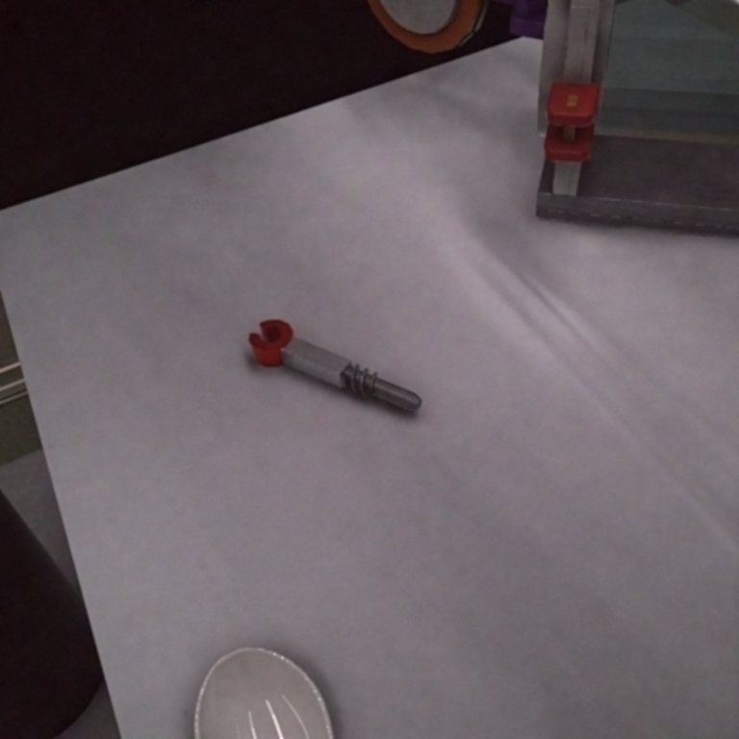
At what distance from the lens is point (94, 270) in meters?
0.454

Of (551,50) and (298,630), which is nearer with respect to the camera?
(298,630)

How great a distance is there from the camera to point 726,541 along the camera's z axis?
315 millimetres

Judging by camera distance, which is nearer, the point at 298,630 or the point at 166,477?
the point at 298,630

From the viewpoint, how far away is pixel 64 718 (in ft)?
2.081

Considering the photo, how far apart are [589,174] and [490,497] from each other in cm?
20.4

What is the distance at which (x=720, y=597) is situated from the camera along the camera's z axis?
0.300 meters

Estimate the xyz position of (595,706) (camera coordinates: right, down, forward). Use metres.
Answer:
(0.076, 0.113, 0.278)

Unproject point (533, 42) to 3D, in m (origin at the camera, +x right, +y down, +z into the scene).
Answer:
(0.116, -0.230, 0.582)

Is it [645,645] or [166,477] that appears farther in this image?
[166,477]

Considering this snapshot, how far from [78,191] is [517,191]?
0.870 ft

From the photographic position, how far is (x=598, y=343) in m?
0.388

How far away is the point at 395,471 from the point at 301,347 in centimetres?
7.8

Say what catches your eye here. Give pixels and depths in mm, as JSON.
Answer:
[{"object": "sealing ring", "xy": [393, 27], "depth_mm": 540}]

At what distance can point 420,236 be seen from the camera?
1.481ft

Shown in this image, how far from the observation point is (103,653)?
0.999 feet

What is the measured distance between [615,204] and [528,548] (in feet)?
0.666

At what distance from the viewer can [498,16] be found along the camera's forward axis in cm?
158.8
